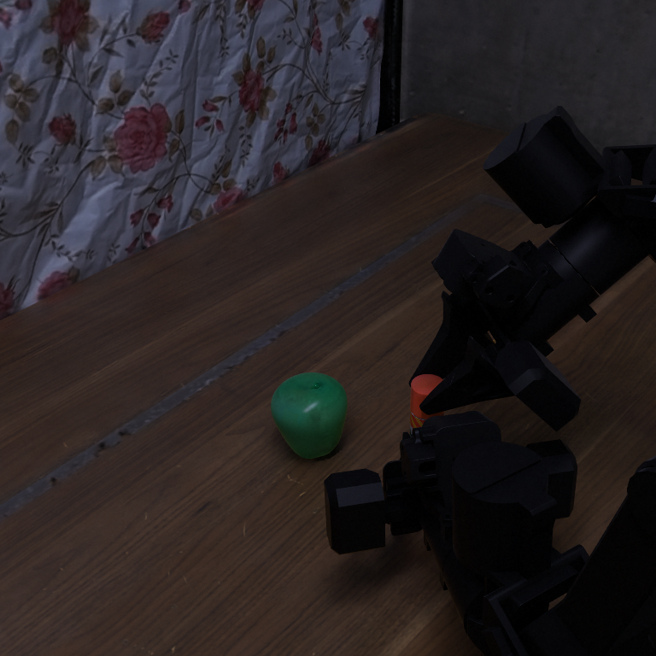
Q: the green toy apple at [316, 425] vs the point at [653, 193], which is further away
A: the green toy apple at [316, 425]
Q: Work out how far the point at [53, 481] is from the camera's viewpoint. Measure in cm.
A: 85.0 cm
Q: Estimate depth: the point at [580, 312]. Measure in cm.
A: 68.6 cm
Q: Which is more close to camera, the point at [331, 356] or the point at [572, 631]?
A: the point at [572, 631]
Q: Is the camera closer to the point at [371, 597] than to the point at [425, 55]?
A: yes
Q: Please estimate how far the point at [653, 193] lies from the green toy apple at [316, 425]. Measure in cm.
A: 35.2 cm
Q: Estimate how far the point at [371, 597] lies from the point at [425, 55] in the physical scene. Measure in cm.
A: 108.6 cm
